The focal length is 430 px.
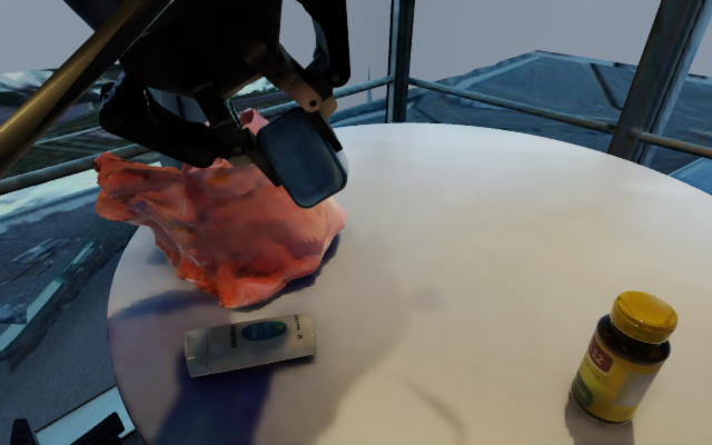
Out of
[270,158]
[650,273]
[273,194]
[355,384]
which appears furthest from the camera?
[650,273]

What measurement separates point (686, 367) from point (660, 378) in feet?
0.12

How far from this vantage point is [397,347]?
1.381 feet

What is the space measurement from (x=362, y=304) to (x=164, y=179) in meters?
0.24

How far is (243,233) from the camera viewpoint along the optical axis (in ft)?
1.45

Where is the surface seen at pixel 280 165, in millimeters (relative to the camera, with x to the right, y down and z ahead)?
(-46, -35, 264)

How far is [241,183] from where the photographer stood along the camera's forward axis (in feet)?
1.41

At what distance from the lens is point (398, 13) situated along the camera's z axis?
1.64m

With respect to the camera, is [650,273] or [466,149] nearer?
[650,273]

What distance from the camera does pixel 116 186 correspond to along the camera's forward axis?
1.285ft

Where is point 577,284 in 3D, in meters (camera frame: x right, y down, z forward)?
(0.263, 0.073, 0.510)

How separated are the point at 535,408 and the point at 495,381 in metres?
0.04

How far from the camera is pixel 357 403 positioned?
367 mm

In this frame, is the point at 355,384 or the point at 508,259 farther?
the point at 508,259

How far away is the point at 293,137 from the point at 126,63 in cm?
9.5

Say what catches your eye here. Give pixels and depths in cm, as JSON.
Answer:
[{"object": "teal mint box", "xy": [320, 165], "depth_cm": 26.5}, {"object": "white shampoo bottle", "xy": [275, 339], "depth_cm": 39.1}]

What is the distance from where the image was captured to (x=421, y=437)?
34.2 cm

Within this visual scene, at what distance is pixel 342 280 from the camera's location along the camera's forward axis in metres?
0.51
